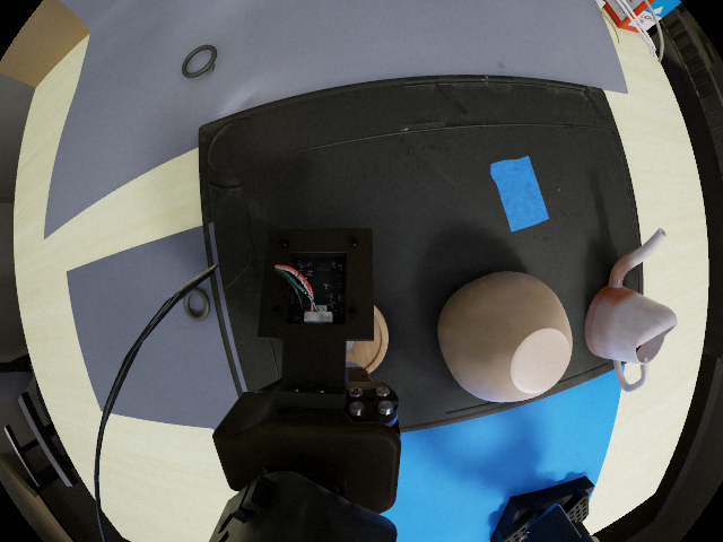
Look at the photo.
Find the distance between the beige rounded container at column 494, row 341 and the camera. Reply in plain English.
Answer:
Estimated at 4.9in.
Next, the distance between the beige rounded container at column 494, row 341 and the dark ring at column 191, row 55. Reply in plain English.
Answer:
That's roughly 12.8in.
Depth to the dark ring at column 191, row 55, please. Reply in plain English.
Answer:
Close to 7.1in.
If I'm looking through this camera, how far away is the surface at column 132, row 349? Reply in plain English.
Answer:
Roughly 3.1in.
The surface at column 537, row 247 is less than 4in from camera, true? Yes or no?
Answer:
No.
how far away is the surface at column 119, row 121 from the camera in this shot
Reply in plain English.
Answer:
Around 7.5in.
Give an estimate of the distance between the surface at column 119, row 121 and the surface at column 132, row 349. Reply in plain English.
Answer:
About 10.5in.
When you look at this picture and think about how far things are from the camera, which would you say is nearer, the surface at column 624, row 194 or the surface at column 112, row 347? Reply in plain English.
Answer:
It's the surface at column 624, row 194.
